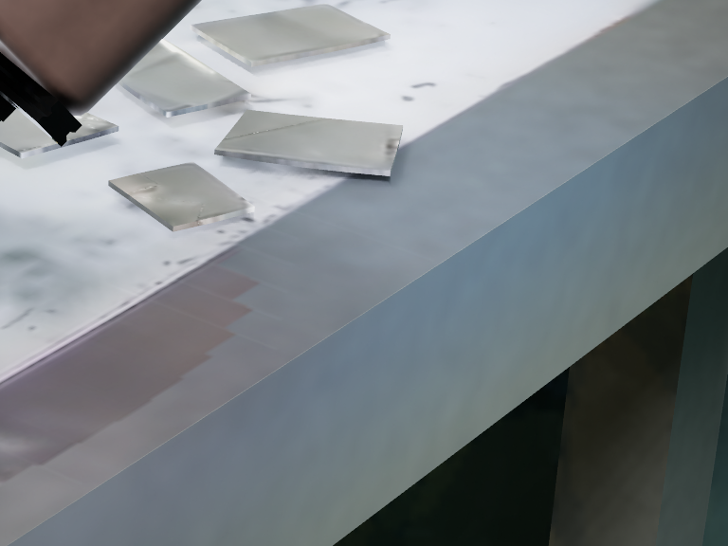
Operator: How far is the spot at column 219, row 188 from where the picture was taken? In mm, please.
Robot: 556
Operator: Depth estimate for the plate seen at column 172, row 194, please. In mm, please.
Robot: 552
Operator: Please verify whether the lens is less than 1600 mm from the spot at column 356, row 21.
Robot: yes
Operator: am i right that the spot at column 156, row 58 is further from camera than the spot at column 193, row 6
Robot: yes
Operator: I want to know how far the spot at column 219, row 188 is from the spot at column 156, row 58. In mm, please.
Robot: 68
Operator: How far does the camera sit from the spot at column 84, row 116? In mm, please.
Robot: 583
